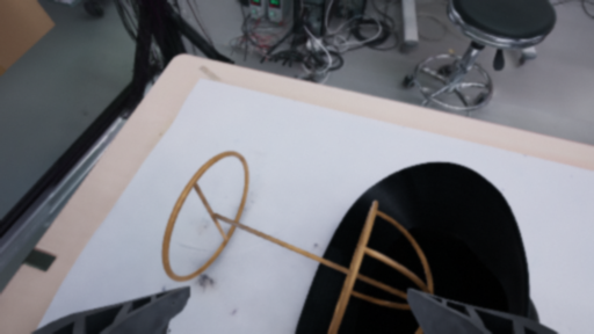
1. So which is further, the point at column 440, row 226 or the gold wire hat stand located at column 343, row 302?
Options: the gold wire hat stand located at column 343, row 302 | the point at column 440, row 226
the point at column 440, row 226
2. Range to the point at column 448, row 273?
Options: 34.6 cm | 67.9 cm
34.6 cm
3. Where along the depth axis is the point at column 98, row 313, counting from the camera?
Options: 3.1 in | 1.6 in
3.1 in
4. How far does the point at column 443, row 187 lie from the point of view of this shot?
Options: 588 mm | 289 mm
289 mm
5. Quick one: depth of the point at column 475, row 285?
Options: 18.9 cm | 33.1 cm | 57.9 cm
33.1 cm
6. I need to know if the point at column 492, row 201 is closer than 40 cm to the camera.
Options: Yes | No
Yes
